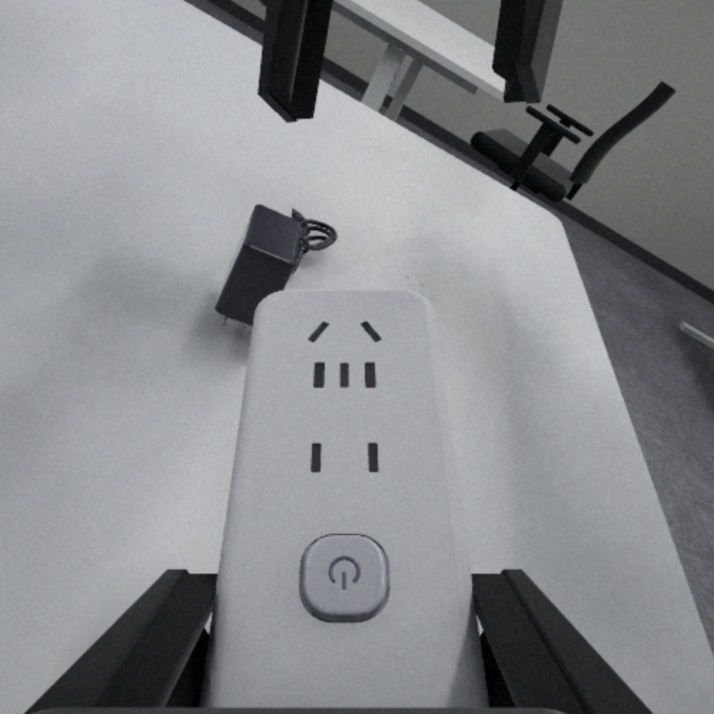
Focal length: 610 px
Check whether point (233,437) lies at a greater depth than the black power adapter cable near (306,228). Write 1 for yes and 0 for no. 0
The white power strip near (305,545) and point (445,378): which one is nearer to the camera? the white power strip near (305,545)
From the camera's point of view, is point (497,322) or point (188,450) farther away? point (497,322)
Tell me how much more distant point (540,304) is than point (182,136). approx. 10.0 cm
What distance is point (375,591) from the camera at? approx. 11.5 cm
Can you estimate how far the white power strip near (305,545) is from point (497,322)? approx. 44.7 cm
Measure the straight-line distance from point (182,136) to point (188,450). approx. 35.2 cm
